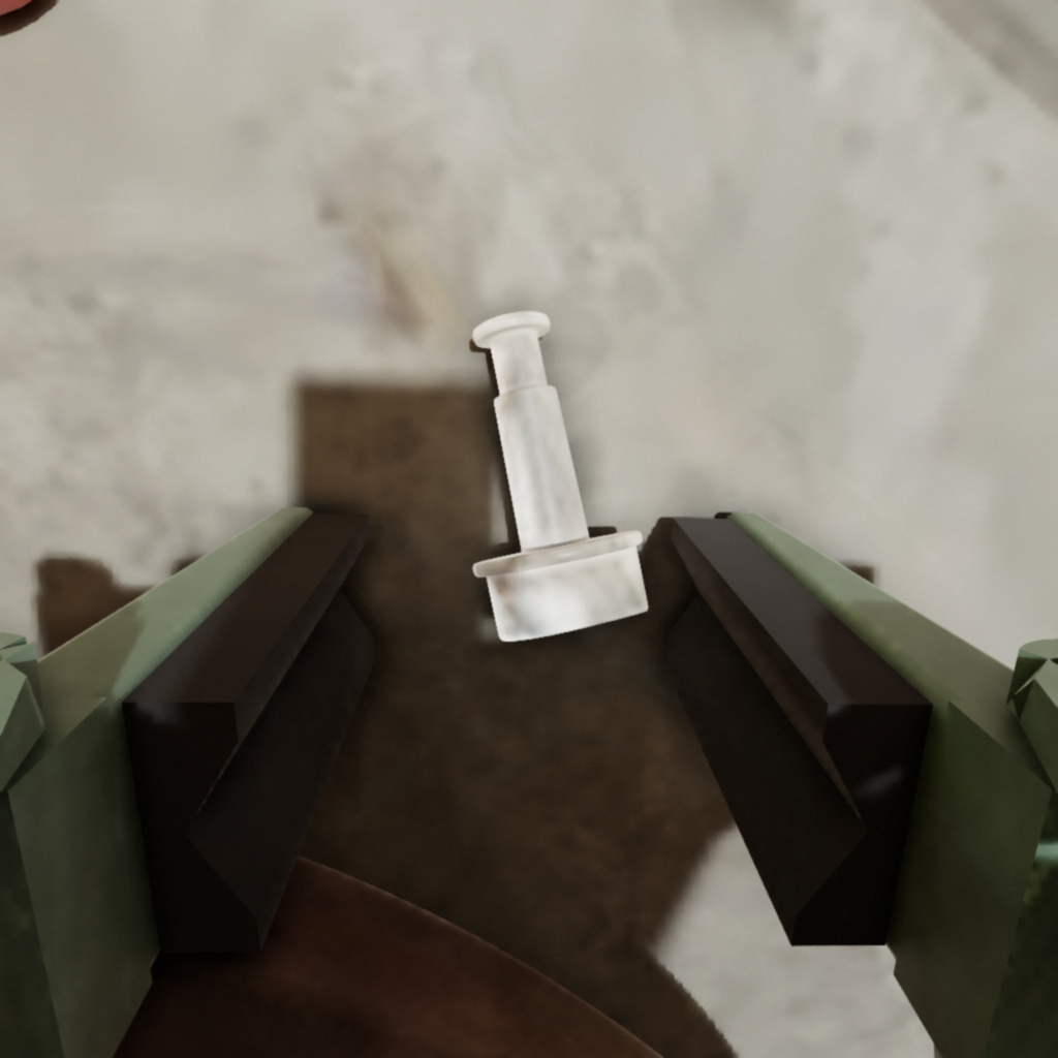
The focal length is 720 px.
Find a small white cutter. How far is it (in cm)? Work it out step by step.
Position in the image: (560, 574)
Opposite edges: (498, 316), (576, 629)
Apparent size = √((576 − 498)² + (629 − 316)²) = 323 px
Physical size ≈ 3.9 cm
Depth = focal length × physical size / apparent size = 720 × 3.9 / 323 = 8.7 cm
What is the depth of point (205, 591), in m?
0.066
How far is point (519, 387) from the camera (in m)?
0.089
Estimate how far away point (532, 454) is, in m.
0.088
